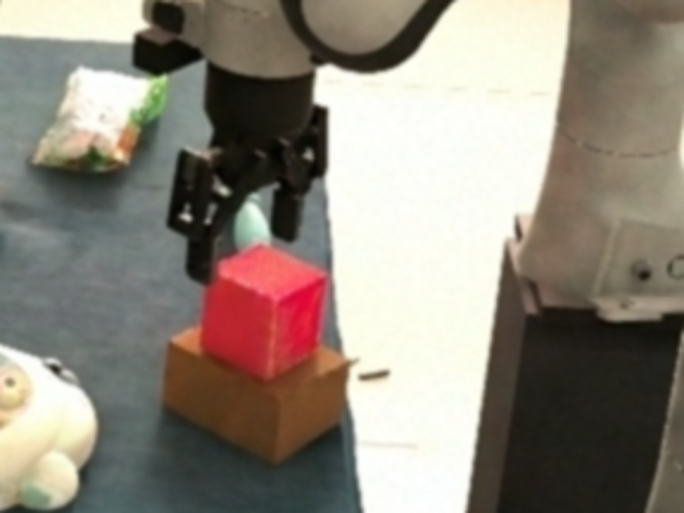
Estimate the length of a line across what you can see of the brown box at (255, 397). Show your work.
Actual size: about 14.2 cm
Endpoints: (164, 381), (341, 412)
Size in the image = sqrt((341 - 164)^2 + (412 - 381)^2) = 180 px
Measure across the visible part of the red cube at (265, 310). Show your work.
Actual size: about 9.3 cm
Endpoints: (238, 365), (292, 259)
Size in the image = sqrt((292 - 238)^2 + (365 - 259)^2) = 119 px
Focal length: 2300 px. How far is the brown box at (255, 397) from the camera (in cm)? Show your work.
Distance from the camera = focal length * actual size / size in the image = 2300 * 14.2 / 180 = 181.4 cm
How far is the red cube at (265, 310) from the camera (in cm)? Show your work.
Distance from the camera = focal length * actual size / size in the image = 2300 * 9.3 / 119 = 179.7 cm
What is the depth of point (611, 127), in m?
1.965
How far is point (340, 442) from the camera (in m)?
1.813
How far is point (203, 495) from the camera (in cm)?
173.5
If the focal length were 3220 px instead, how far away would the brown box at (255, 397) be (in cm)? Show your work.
Distance from the camera = focal length * actual size / size in the image = 3220 * 14.2 / 180 = 254.0 cm
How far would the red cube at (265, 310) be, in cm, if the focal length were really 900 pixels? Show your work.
Distance from the camera = focal length * actual size / size in the image = 900 * 9.3 / 119 = 70.3 cm
